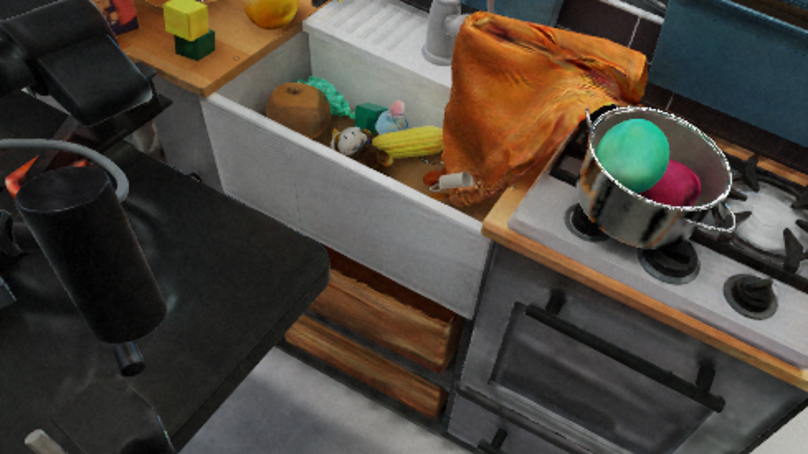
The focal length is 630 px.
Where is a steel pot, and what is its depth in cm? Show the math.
Position in the image: (668, 223)
Edge pixels: (580, 171), (731, 187)
Span in the image = sqrt((731 - 580)**2 + (187 - 171)**2) = 152 px
Physical span ~ 12.8 cm
Distance from the camera = focal length * physical span / span in the image = 630 * 12.8 / 152 = 53.1 cm
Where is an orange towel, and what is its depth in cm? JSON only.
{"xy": [494, 98], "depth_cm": 60.0}
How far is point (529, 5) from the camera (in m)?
0.691
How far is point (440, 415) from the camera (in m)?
1.033
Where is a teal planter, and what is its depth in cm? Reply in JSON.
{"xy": [793, 68], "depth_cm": 60.7}
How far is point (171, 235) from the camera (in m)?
0.373
